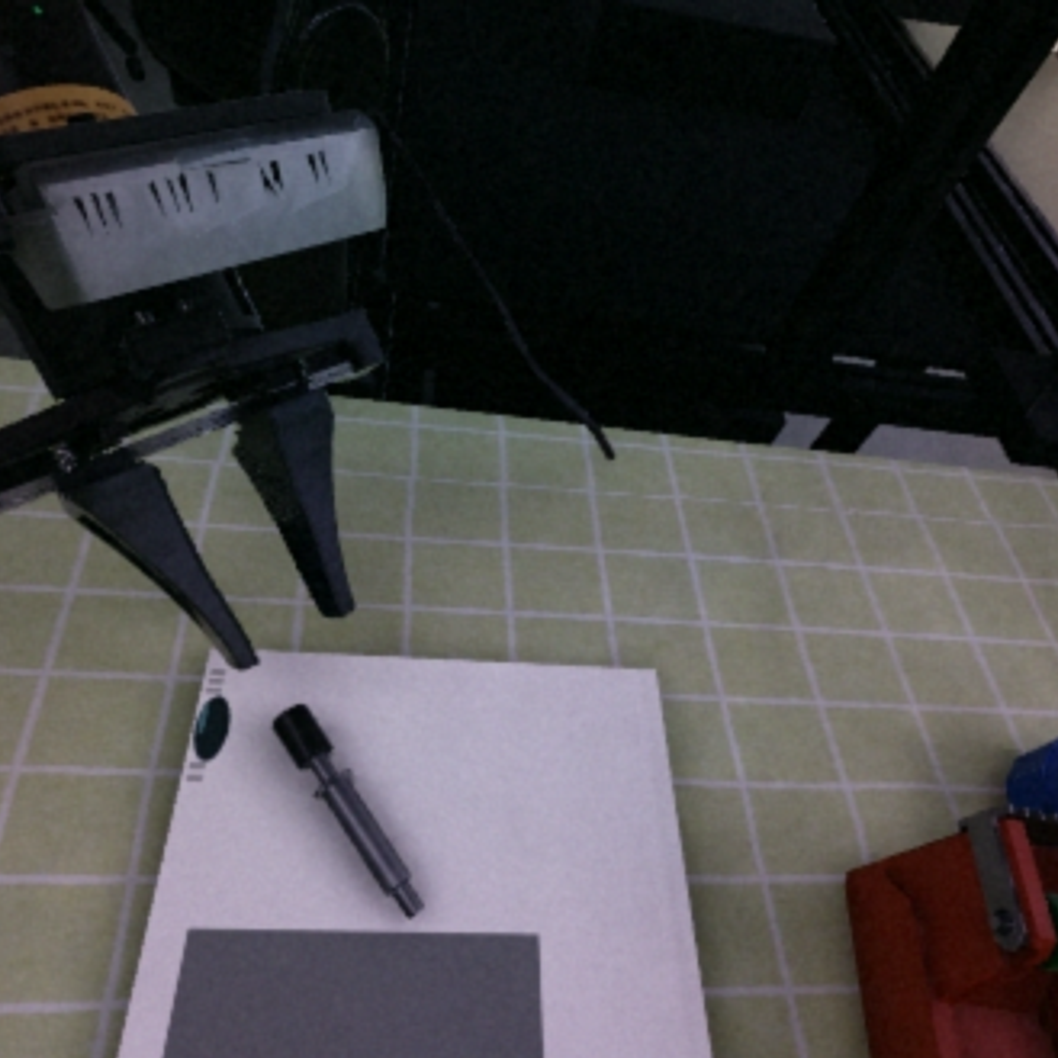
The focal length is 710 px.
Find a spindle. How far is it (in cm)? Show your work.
Pixel: (307, 744)
Endpoints: (283, 710), (418, 912)
Size in pixels = √((418 - 283)² + (912 - 710)²) = 243 px
Actual size ≈ 8.4 cm
Distance from the camera = focal length · actual size / size in pixels = 710 · 8.4 / 243 = 24.5 cm
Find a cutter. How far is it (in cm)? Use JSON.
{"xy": [1037, 824], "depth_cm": 22.2}
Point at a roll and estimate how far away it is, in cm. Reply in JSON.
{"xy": [1043, 783], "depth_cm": 28.8}
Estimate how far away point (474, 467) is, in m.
0.370
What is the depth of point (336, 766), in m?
0.264
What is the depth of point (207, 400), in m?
0.244
